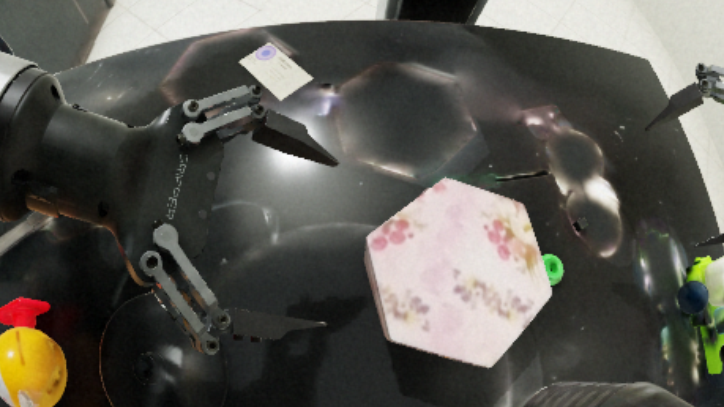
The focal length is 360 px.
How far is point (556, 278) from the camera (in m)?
0.335
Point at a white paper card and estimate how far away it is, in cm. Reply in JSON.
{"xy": [275, 79], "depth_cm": 38.1}
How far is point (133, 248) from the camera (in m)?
0.124
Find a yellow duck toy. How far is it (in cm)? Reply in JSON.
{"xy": [32, 374], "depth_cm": 18.1}
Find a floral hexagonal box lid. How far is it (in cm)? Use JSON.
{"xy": [469, 243], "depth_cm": 27.1}
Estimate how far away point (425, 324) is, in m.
0.248
